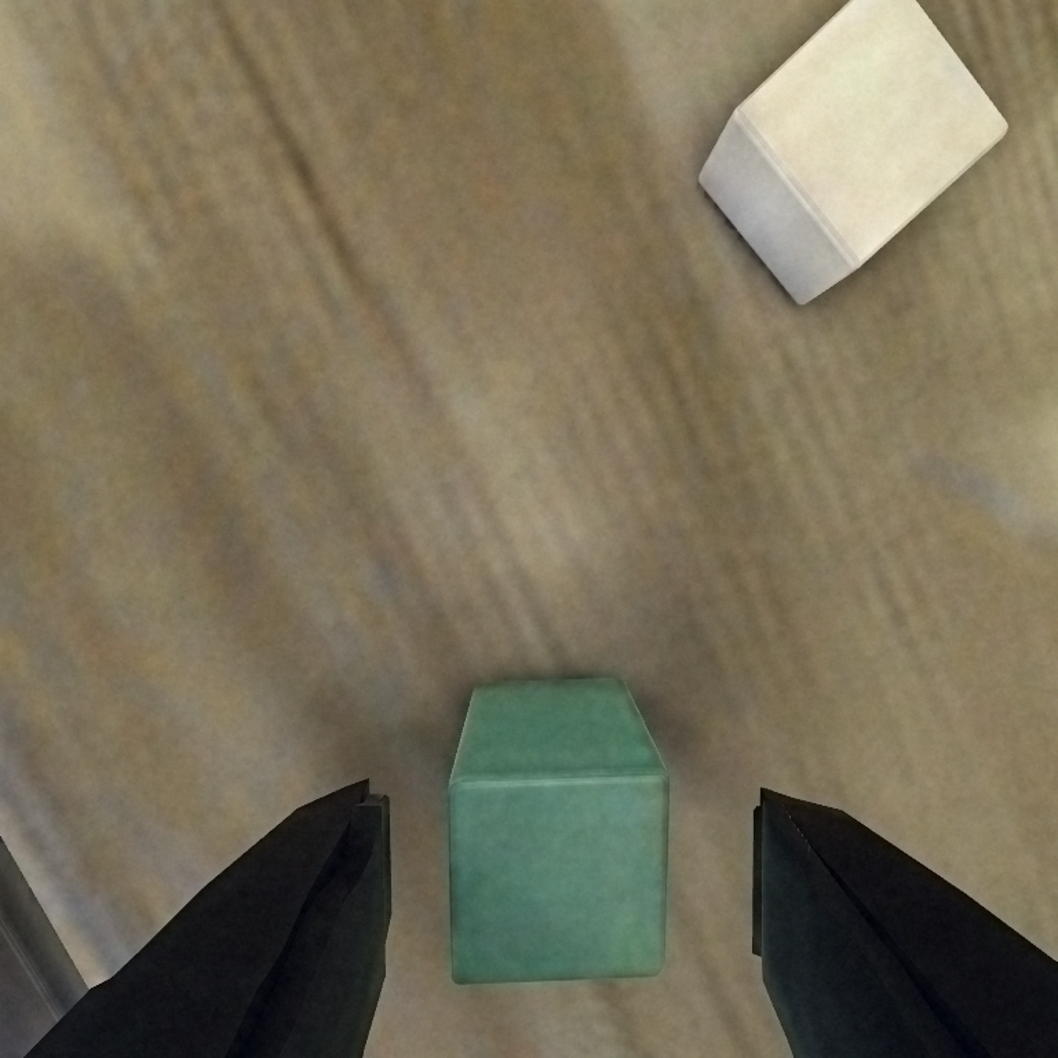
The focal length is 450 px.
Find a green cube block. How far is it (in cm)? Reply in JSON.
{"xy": [558, 889], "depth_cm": 6.0}
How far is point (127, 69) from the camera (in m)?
0.079
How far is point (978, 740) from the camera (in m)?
0.091
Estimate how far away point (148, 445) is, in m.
0.085
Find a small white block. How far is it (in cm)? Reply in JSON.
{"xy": [779, 174], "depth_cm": 6.8}
